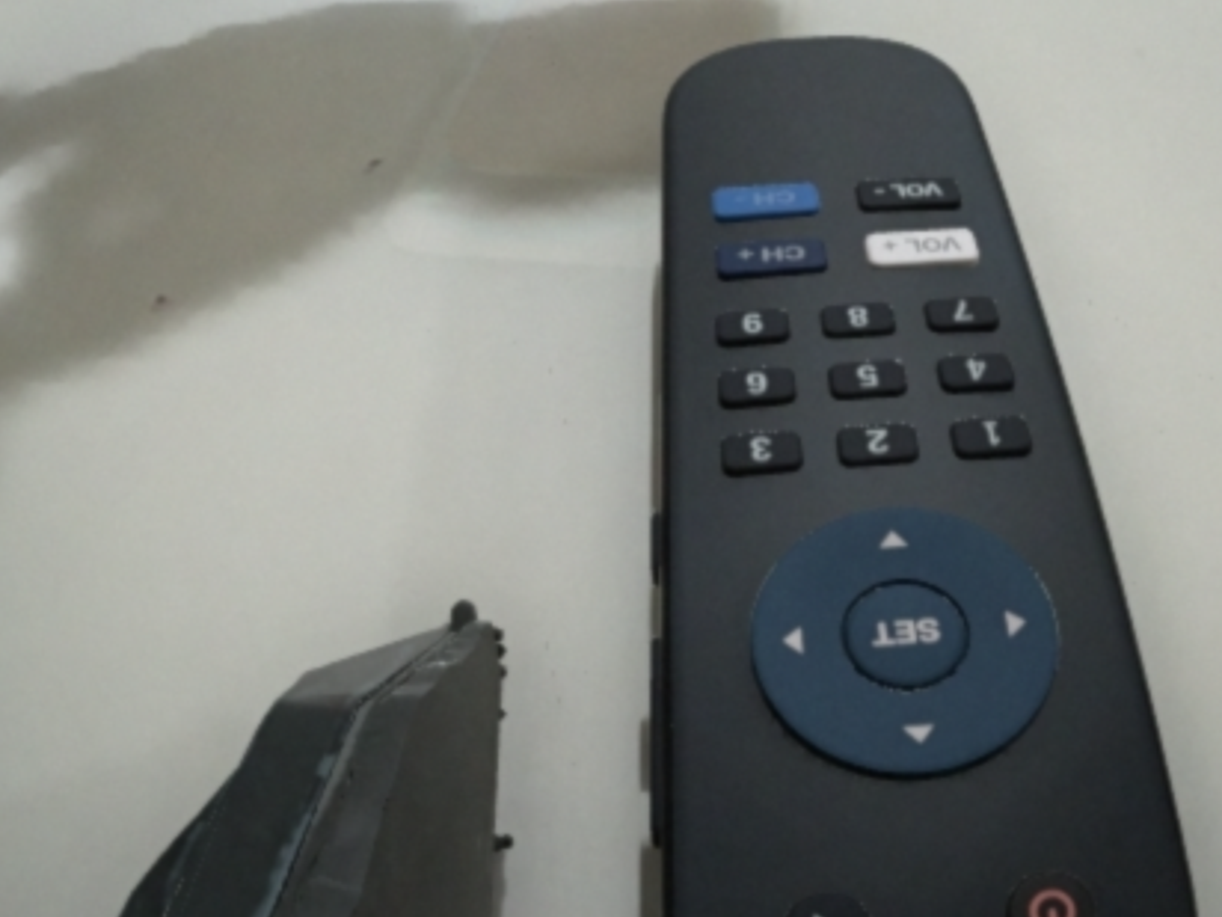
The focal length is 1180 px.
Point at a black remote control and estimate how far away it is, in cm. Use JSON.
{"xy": [879, 909], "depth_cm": 8.2}
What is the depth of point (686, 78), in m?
0.16
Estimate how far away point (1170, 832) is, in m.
0.08
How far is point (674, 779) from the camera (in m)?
0.09
